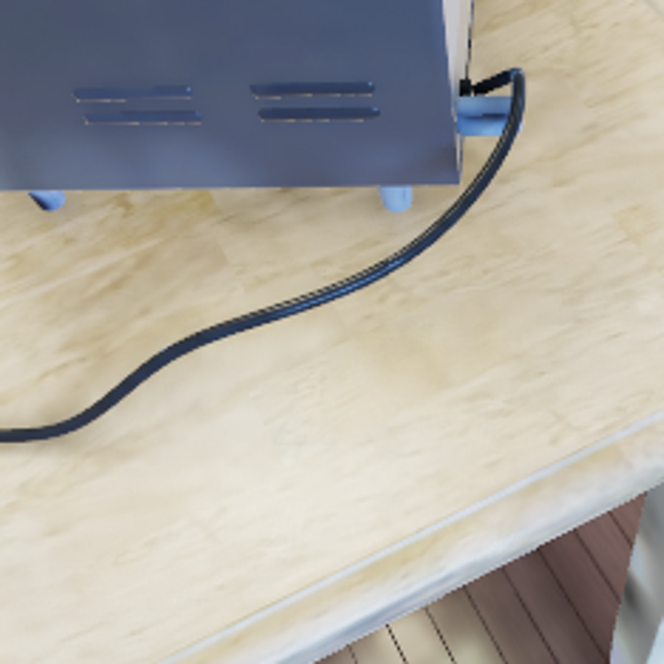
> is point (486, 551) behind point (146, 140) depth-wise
no
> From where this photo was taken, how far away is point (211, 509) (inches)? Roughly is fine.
15 inches
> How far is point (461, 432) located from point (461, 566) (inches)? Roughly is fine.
2 inches
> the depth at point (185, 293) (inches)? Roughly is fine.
17 inches
